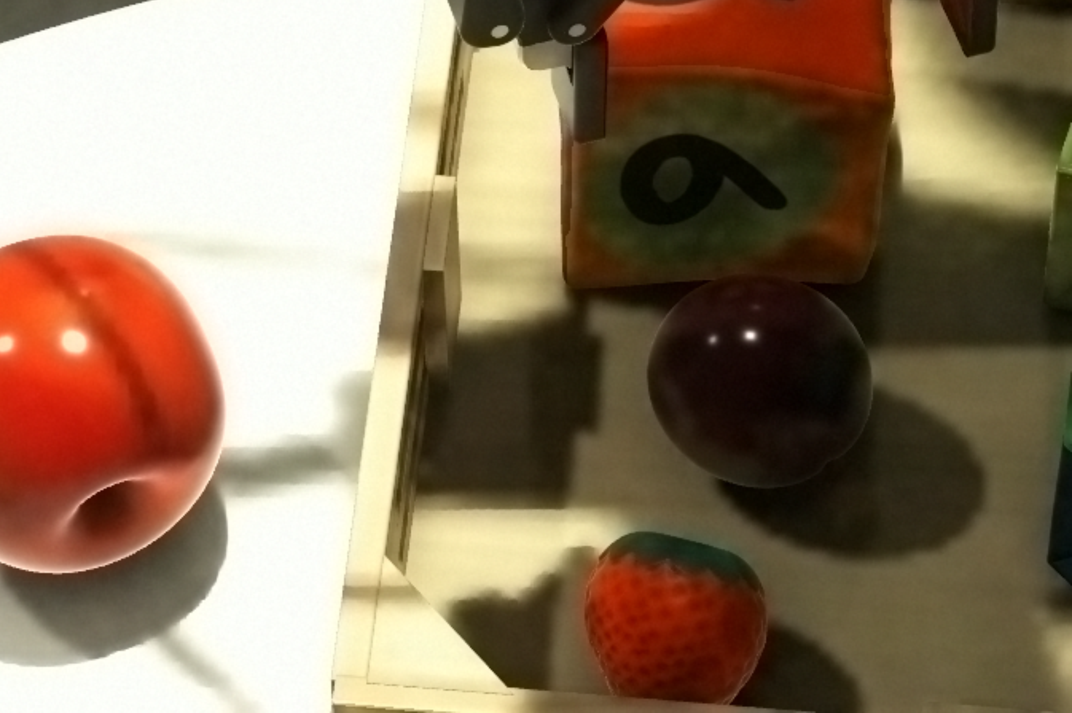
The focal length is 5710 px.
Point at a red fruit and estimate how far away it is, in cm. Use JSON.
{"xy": [19, 446], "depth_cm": 132.8}
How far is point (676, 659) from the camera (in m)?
1.313
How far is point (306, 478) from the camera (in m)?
1.396
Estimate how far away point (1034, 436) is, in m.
1.389
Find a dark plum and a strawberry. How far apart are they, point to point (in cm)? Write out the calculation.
Dark plum: at (798, 371), depth ≈ 134.8 cm
Strawberry: at (655, 642), depth ≈ 131.4 cm
Gap across the image ≈ 7.0 cm
Depth gap = 134.8 - 131.4 = 3.4 cm
Straight-line distance = sqrt(gap across the image^2 + depth gap^2) = sqrt(7.0^2 + 3.4^2) = 7.8 cm
